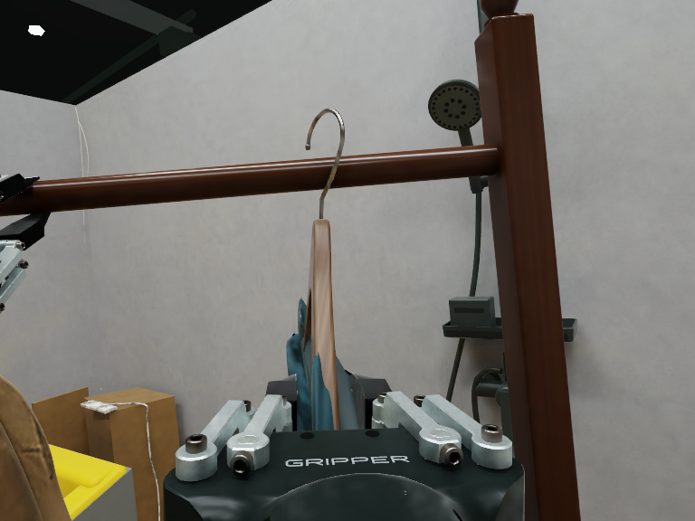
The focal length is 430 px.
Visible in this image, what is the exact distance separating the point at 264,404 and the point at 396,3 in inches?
52.18

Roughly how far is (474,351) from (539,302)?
2.874ft

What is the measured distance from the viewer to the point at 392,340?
4.249ft

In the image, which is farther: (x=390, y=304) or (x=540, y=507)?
(x=390, y=304)

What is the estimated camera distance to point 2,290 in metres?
0.264

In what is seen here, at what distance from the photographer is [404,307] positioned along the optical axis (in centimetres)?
126.7

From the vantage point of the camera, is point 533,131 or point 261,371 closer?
point 533,131

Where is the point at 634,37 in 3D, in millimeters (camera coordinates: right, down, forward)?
(606, -472, 942)

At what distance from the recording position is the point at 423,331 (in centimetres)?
124.0

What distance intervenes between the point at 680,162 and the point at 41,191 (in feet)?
3.627

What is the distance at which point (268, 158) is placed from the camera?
149.5cm

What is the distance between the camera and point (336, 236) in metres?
1.372

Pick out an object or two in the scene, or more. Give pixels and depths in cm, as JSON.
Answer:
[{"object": "brown hanger", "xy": [318, 326], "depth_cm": 25.5}, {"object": "dark brown clothes rack", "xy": [555, 484], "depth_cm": 34.4}]

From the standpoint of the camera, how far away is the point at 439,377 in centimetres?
122.7

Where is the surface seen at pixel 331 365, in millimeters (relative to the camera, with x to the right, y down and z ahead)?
(-9, 57, 233)

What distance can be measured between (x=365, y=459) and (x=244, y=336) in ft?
5.162

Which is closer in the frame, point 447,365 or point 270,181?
point 270,181

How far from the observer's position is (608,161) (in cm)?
98.3
